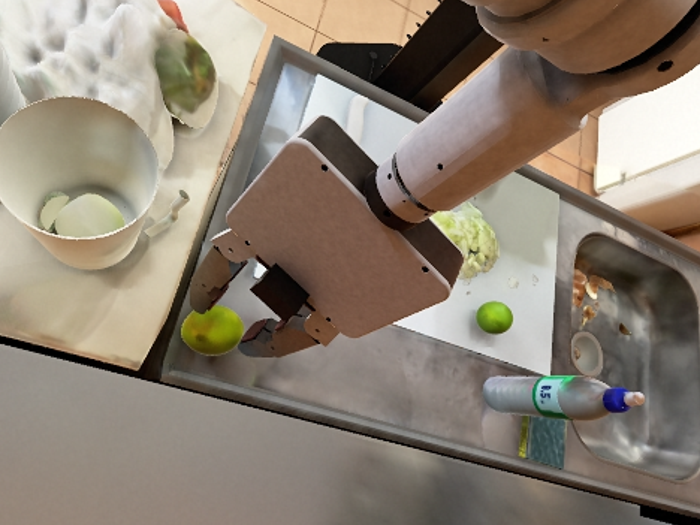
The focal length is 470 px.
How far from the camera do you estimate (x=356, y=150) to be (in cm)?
32.1

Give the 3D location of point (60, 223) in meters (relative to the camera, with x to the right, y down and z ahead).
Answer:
(-0.318, -0.043, 0.491)

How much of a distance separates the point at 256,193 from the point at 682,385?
107.0cm

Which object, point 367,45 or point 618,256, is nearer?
point 618,256

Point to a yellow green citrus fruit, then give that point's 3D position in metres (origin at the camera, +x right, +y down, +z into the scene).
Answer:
(205, 338), at (-0.166, 0.086, 0.523)

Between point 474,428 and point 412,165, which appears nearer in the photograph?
point 412,165

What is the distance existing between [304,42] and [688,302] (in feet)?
4.94

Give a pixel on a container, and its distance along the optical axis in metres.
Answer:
(50, 159), 0.452 metres

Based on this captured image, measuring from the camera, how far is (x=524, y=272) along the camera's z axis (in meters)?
0.84

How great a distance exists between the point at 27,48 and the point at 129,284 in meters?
0.28

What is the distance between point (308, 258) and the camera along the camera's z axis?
0.36 m

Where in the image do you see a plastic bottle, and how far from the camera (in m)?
[563,394], 0.617 m

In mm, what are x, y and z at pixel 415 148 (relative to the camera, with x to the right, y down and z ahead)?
(36, -65, 268)

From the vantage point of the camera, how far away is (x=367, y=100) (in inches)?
29.69

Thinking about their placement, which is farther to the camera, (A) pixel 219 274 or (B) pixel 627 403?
(B) pixel 627 403

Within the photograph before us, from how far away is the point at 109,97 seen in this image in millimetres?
506

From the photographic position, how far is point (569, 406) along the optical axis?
0.61 meters

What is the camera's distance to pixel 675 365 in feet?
3.47

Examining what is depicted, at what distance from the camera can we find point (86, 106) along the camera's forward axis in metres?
0.40

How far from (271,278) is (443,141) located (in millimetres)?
187
